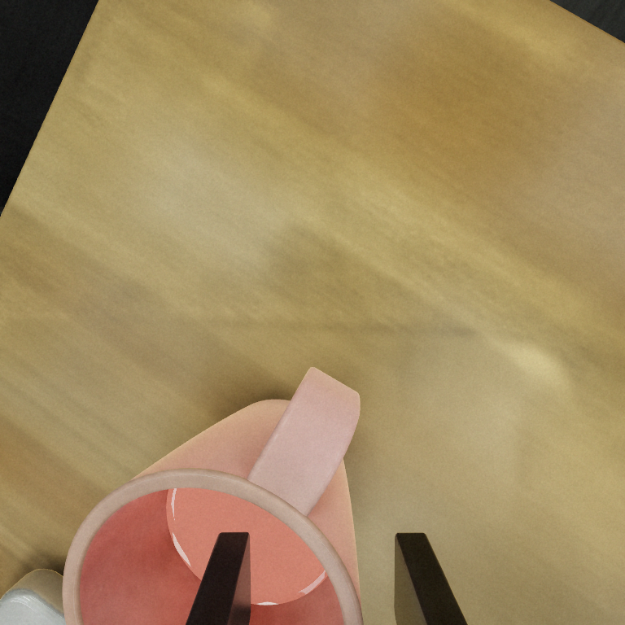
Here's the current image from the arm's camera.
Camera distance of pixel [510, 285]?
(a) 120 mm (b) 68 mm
a
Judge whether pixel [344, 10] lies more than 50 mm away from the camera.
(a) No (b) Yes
b
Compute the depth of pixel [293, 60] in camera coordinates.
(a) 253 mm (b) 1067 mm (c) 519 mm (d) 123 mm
d
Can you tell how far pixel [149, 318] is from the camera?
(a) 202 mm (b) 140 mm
b
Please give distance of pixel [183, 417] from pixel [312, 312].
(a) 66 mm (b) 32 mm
a
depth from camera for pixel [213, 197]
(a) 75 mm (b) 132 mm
b
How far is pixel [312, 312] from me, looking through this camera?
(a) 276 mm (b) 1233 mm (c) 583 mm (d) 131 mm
d
